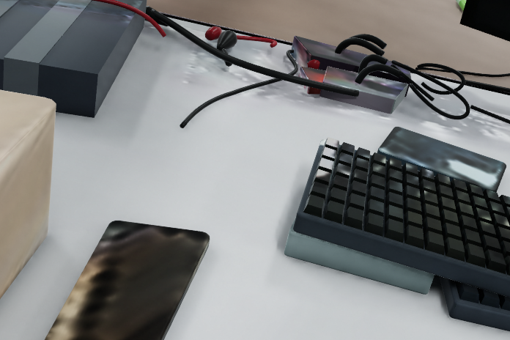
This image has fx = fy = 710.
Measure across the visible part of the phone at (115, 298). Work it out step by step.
Physical size ≈ 6.3 cm
Edge pixels: (77, 280), (171, 325)
Size in pixels = √((171 − 77)² + (325 − 280)²) = 104 px
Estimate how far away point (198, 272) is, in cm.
46.3
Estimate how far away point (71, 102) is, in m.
0.597
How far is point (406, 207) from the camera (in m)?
0.521
